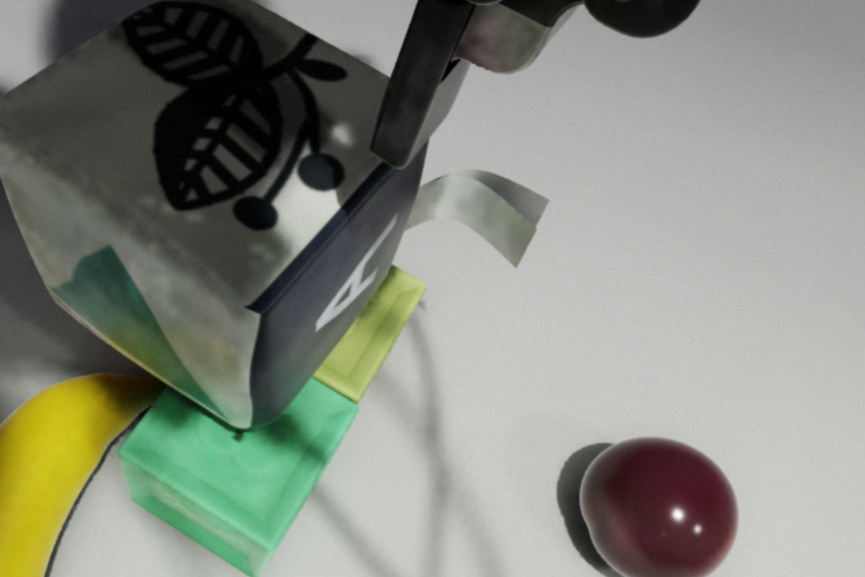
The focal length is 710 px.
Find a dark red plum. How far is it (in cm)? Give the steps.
Position in the image: (642, 519)
Edge pixels: (590, 537), (731, 485)
Size in pixels = sqrt((731 - 590)^2 + (537 - 485)^2) = 150 px
Real size ≈ 5.0 cm
Distance from the camera = focal length * real size / size in pixels = 710 * 5.0 / 150 = 23.7 cm
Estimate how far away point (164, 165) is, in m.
0.153
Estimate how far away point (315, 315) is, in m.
0.177
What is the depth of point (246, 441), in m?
0.215
